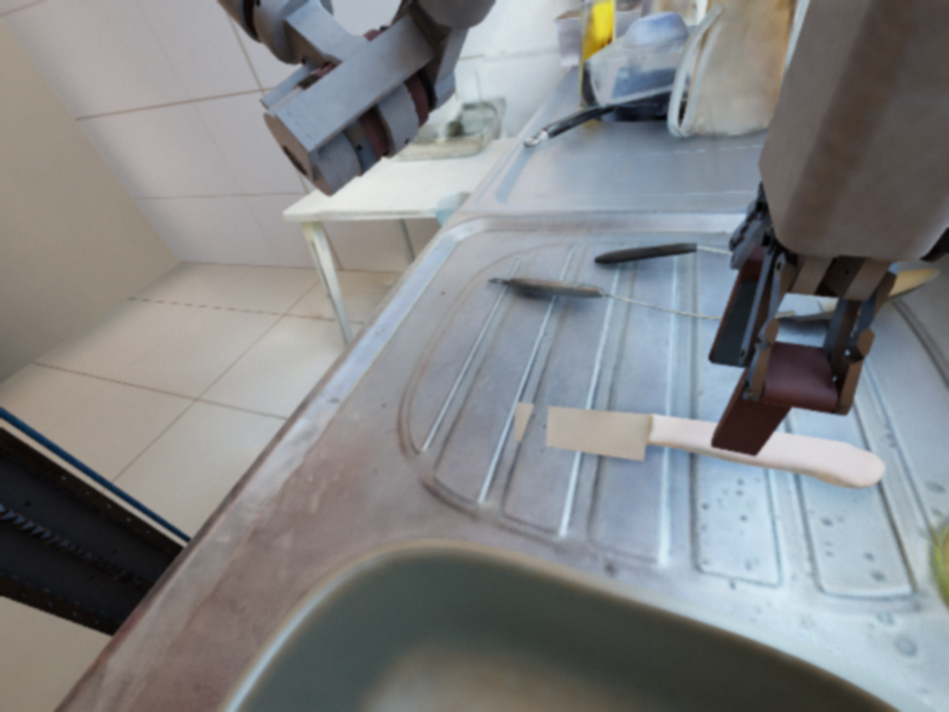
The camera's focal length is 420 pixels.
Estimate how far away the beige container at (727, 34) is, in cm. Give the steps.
Actual size ≈ 15.5 cm
Edge pixels: (680, 57), (782, 78)
Size in the image = sqrt((782 - 680)^2 + (78 - 57)^2) = 104 px
Distance from the camera = focal length * actual size / size in the image = 420 * 15.5 / 104 = 62.6 cm
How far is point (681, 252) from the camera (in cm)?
39.1
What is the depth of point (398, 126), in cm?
30.0
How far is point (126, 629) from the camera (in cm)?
23.7
